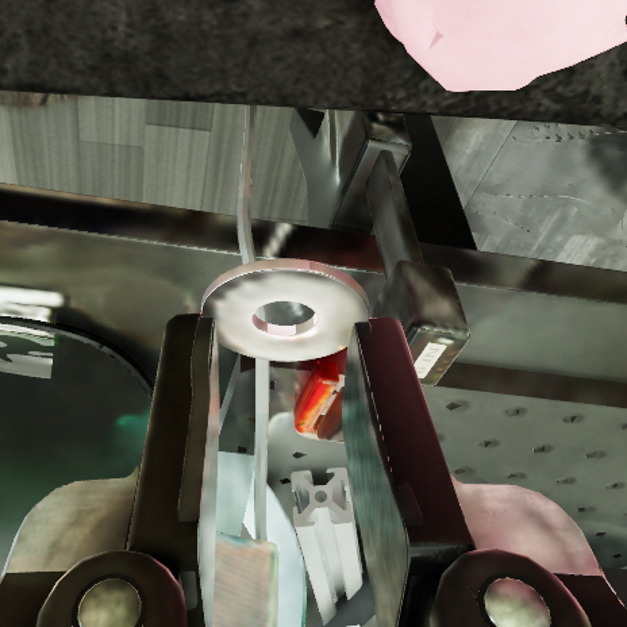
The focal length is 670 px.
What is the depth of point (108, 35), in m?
0.196
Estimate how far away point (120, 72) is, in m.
0.204
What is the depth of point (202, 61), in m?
0.202
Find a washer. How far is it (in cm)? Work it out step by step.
Position in the image: (329, 322)
Edges: (201, 309), (368, 309)
Apparent size = 368 - 201 = 167 px
Actual size ≈ 2.2 cm
Distance from the camera = focal length · actual size / apparent size = 670 · 2.2 / 167 = 8.8 cm
